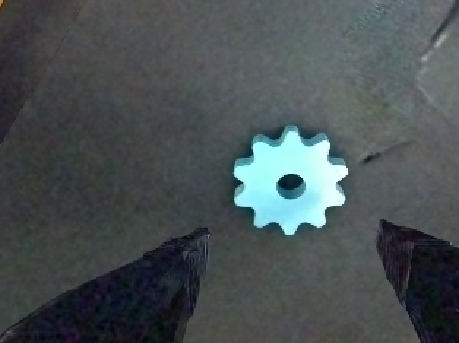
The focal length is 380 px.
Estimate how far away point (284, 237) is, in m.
0.198
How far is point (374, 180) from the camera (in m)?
0.186
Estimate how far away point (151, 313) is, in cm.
8.9
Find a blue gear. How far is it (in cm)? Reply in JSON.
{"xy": [271, 199], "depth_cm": 17.7}
